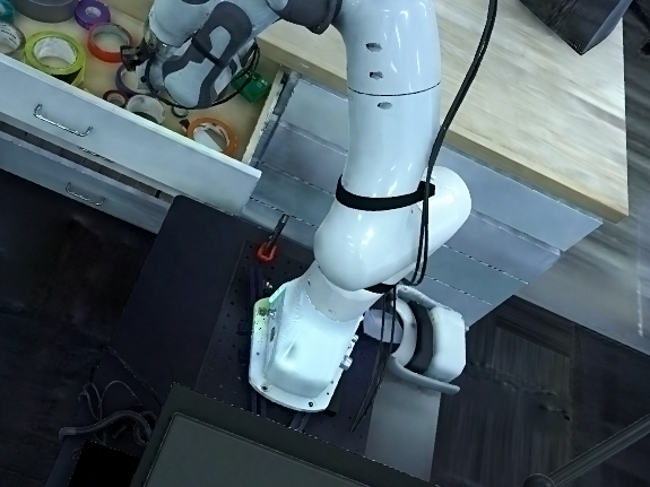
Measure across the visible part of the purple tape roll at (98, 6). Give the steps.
Actual size ≈ 7.5 cm
Edge pixels: (74, 15), (110, 15)
Size in the image = 110 - 74 = 36 px
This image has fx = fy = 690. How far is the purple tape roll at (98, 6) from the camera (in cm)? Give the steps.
Depth = focal length × actual size / size in the image = 690 × 7.5 / 36 = 143.8 cm
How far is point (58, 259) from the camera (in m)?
1.990
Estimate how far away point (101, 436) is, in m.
1.038
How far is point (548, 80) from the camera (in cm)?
169.5
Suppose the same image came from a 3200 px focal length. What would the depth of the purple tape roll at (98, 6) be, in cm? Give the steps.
Depth = focal length × actual size / size in the image = 3200 × 7.5 / 36 = 666.7 cm
